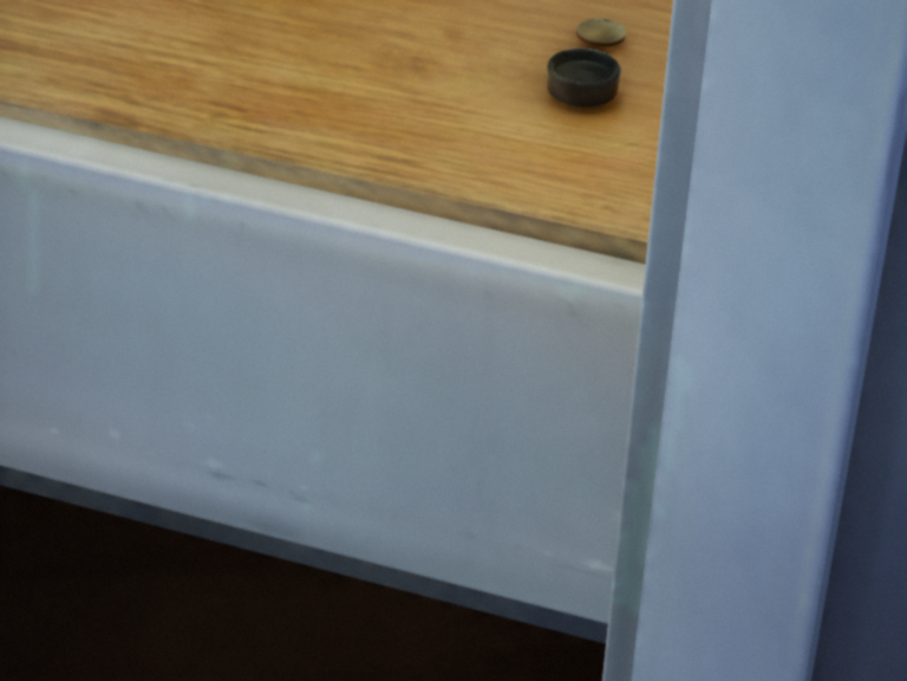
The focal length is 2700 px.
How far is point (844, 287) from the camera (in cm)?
69.9
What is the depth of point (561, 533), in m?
0.93
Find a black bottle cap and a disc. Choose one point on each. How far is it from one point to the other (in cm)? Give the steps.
Black bottle cap: pixel (586, 73), depth ≈ 94.3 cm
Disc: pixel (595, 30), depth ≈ 97.7 cm
Difference across the image ≈ 2.0 cm
Depth difference = 97.7 − 94.3 = 3.4 cm
Total distance = √(difference across the image² + depth difference²) = √(2.0² + 3.4²) = 3.9 cm
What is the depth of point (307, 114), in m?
0.93
